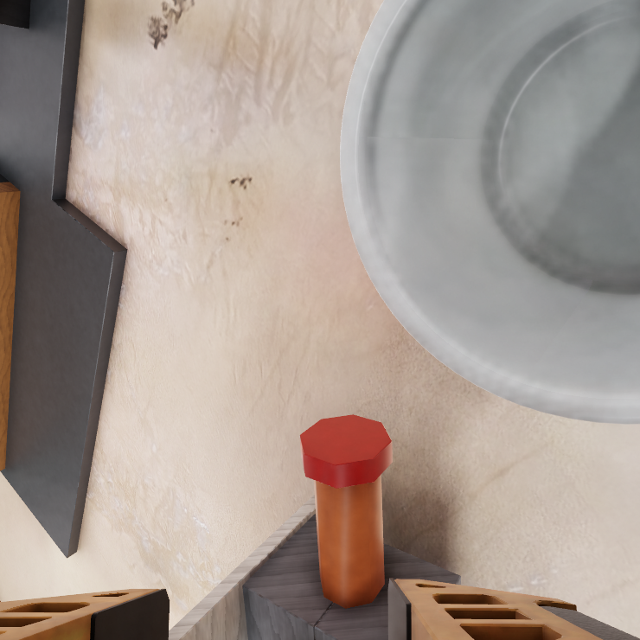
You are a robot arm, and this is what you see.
In camera coordinates, the spot at x=141, y=496 has a depth of 31.0 cm.
In camera coordinates, the spot at x=257, y=272 has a depth of 20.5 cm.
In camera coordinates, the spot at x=553, y=433 has a depth of 15.0 cm.
In camera coordinates, the spot at x=566, y=545 has a depth of 15.8 cm.
In camera coordinates, the spot at x=587, y=402 has a depth of 6.9 cm.
In camera coordinates, the spot at x=221, y=409 has a depth of 24.3 cm.
The picture puts the spot at x=102, y=141 at a depth of 24.2 cm.
